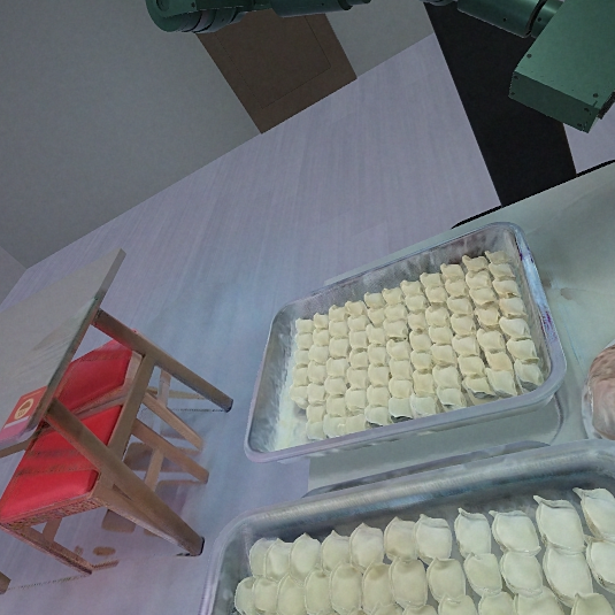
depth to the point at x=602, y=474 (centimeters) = 40
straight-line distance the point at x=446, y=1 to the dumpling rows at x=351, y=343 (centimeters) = 41
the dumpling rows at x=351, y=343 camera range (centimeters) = 71
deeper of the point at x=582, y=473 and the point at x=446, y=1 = point at x=446, y=1
